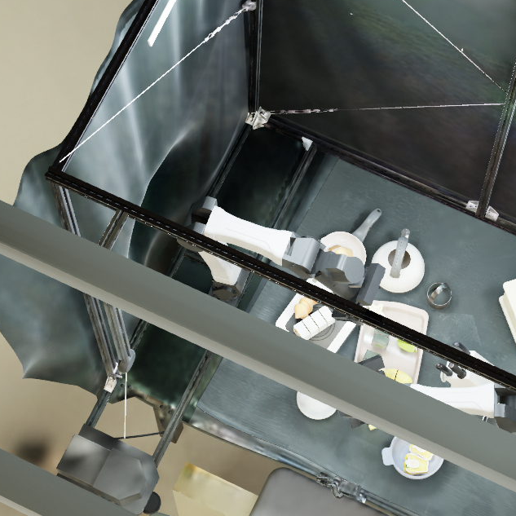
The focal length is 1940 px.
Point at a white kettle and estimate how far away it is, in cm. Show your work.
Location: (400, 252)
Opposite edges: (387, 243), (410, 290)
Size in pixels = sqrt((410 - 387)^2 + (290 - 243)^2) = 52 px
Real size: about 12.5 cm
Distance from the camera = focal length * real size / size in pixels = 1940 * 12.5 / 52 = 466.3 cm
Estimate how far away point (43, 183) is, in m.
3.460
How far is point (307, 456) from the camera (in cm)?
444.2
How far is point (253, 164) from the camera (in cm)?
471.5
